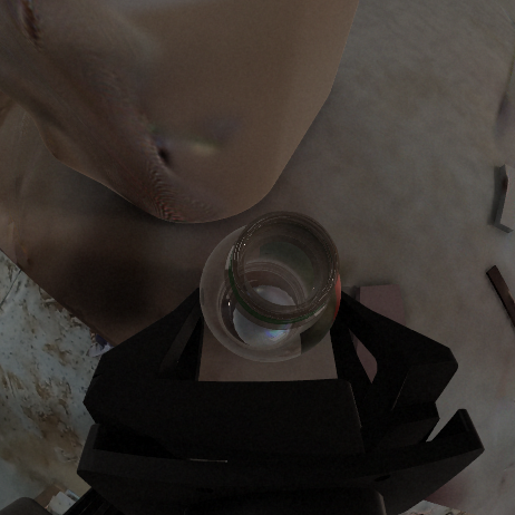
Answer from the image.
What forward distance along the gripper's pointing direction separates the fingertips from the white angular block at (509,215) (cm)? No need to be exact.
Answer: About 16 cm along the axis.
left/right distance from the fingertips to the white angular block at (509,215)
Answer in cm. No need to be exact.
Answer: Something like 31 cm right.
